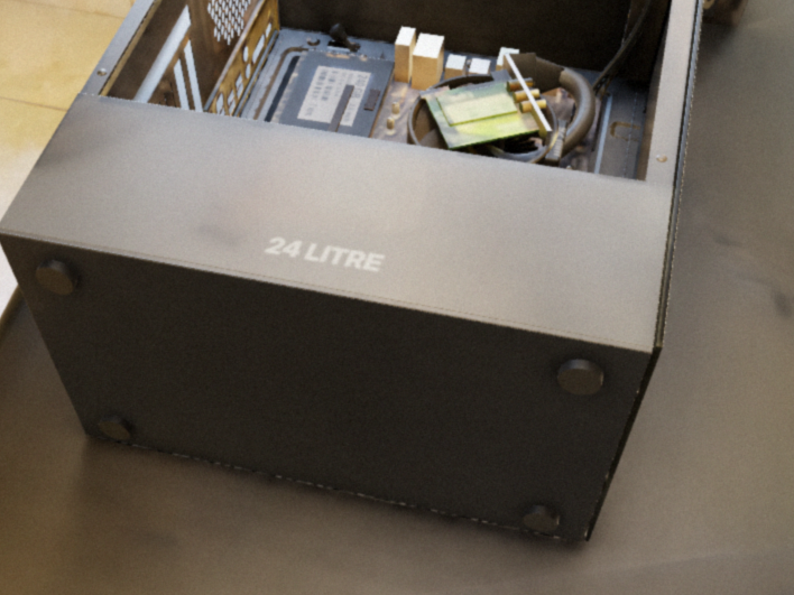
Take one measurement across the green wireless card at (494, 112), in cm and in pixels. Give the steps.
Real size: about 7.7 cm
Endpoints: (442, 136), (539, 93)
Size in pixels = sqrt((539 - 442)^2 + (136 - 93)^2) = 106 px
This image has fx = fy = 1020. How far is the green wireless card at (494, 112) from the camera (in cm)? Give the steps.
Distance = focal length * real size / size in pixels = 1020 * 7.7 / 106 = 74.1 cm
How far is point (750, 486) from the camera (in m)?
0.633
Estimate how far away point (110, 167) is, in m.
0.519
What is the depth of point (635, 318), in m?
0.455
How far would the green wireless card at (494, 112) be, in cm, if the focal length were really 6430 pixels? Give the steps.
Distance = focal length * real size / size in pixels = 6430 * 7.7 / 106 = 467.1 cm
